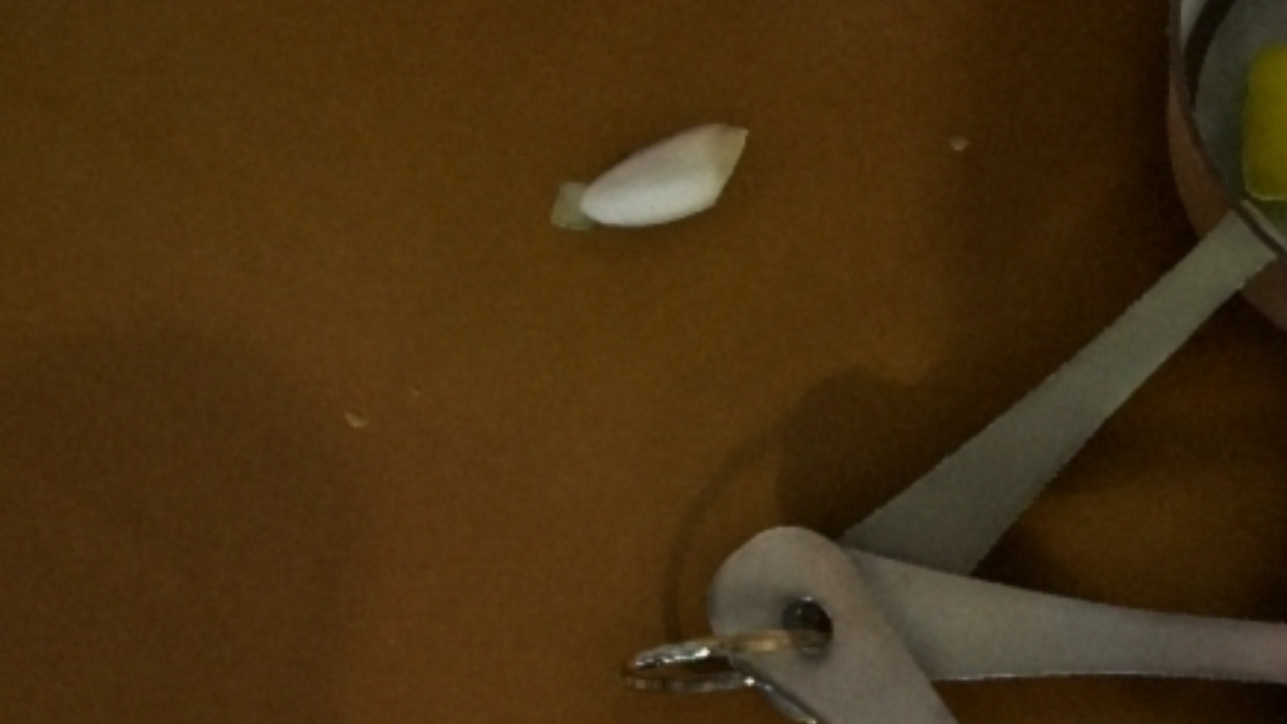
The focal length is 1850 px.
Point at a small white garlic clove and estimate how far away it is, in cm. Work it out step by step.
Position in the image: (658, 181)
Opposite edges: (560, 223), (742, 150)
Span in the image = sqrt((742 - 560)^2 + (223 - 150)^2) = 196 px
Real span ≈ 3.0 cm
Depth = focal length * real span / span in the image = 1850 * 3.0 / 196 = 28.3 cm
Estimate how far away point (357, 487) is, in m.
0.270
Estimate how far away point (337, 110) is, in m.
0.290
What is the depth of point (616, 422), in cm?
27.3
